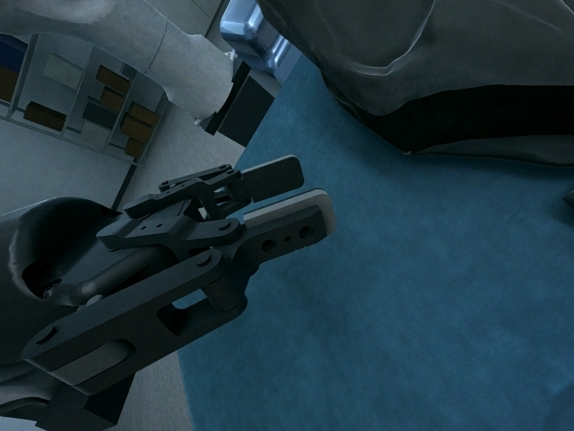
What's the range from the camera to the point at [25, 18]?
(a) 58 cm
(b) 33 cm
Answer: b
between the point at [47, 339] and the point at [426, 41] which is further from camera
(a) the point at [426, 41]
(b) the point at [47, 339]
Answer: a
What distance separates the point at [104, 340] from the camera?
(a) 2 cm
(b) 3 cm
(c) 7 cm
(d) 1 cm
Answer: c
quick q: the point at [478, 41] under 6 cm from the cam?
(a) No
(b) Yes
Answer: a
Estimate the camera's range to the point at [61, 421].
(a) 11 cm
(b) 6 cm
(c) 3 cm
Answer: a
